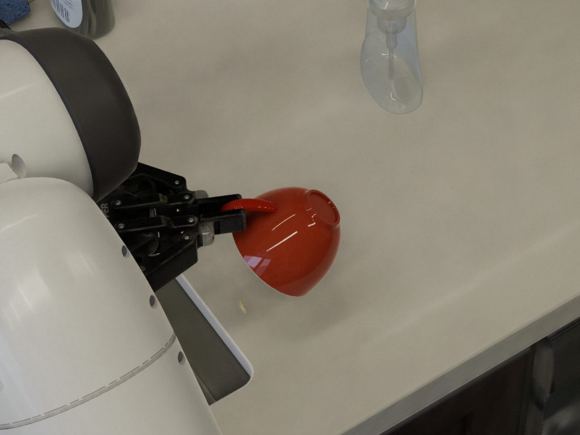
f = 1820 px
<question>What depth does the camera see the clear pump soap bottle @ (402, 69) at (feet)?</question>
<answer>5.5</answer>
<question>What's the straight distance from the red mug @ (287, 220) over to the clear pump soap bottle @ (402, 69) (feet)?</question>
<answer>0.8</answer>
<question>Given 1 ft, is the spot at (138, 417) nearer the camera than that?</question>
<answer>no</answer>
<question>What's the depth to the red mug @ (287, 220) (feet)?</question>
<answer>4.9</answer>
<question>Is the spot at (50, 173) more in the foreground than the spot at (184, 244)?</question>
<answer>yes</answer>
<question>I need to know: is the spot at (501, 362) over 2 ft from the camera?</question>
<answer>yes</answer>
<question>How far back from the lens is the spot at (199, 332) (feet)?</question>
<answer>5.5</answer>
